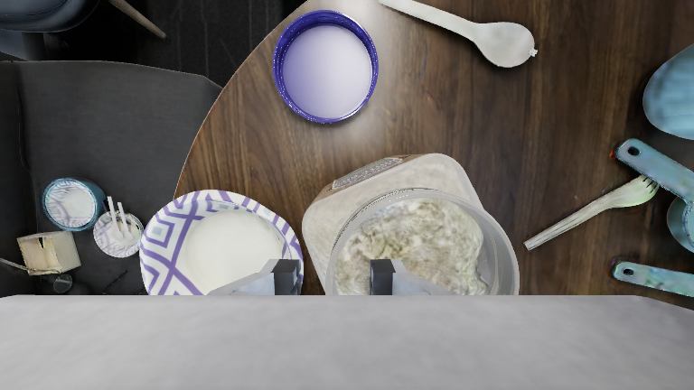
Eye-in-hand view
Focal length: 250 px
The wooden spoon at <499, 51> is how far from the camera (cm)? 24.0 centimetres
Please determine whether the box at <30, 246> is closer to the camera than the purple lid at <337, 45>. True or false? false
In this picture, how far from the camera is the spot at <629, 24> (cm)? 23.9 centimetres
Of the teal bowl at <98, 203> and the small teal measuring cup at <651, 277>, which has the smaller depth? the small teal measuring cup
